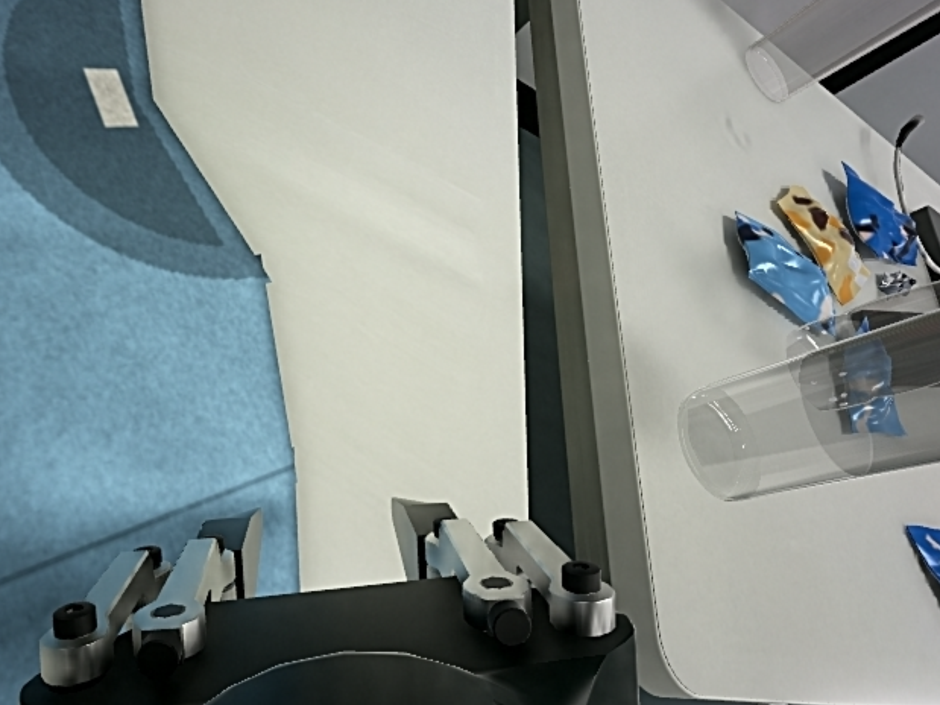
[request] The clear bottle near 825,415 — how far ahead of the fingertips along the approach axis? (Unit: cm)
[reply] 8.3 centimeters
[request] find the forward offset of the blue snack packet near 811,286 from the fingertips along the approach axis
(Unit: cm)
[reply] 25.6 centimeters
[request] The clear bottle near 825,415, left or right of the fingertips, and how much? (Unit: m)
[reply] right: 0.225 meters
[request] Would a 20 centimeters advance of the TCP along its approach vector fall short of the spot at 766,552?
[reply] no
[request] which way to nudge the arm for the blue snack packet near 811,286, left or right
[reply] right
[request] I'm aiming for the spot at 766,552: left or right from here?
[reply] right
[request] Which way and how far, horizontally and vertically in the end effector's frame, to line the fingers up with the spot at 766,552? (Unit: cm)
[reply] right: 24.5 centimeters, down: 7.3 centimeters
